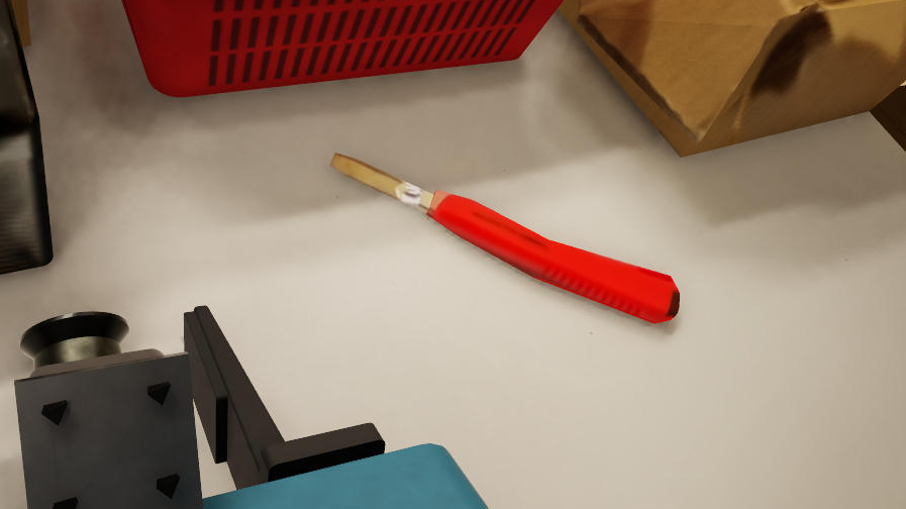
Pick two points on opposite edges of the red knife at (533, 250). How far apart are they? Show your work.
True size ~ 13.6 cm
Edges: (372, 188), (679, 306)
Size in pixels = sqrt((679 - 372)**2 + (306 - 188)**2) = 329 px
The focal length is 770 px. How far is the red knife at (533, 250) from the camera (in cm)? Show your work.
Distance = focal length * true size / size in pixels = 770 * 13.6 / 329 = 31.8 cm
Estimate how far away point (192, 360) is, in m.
0.218
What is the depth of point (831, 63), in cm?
36.8
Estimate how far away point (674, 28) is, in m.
0.335
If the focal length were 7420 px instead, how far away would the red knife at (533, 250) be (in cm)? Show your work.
Distance = focal length * true size / size in pixels = 7420 * 13.6 / 329 = 306.7 cm
